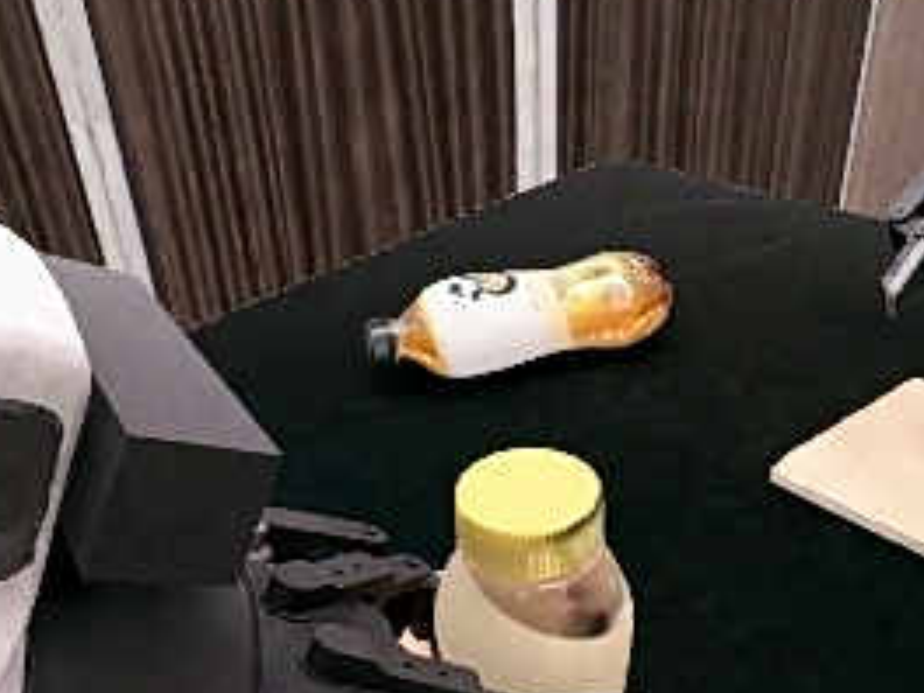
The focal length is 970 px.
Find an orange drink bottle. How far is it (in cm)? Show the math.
Position in the image: (442, 337)
Edges: (392, 338), (671, 291)
Size in the image = sqrt((671 - 392)^2 + (338 - 291)^2) = 283 px
Physical size ≈ 19.8 cm
Distance = focal length * physical size / size in the image = 970 * 19.8 / 283 = 67.9 cm
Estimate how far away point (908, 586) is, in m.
0.490
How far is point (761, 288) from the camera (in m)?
0.784
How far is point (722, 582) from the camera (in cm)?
49.9
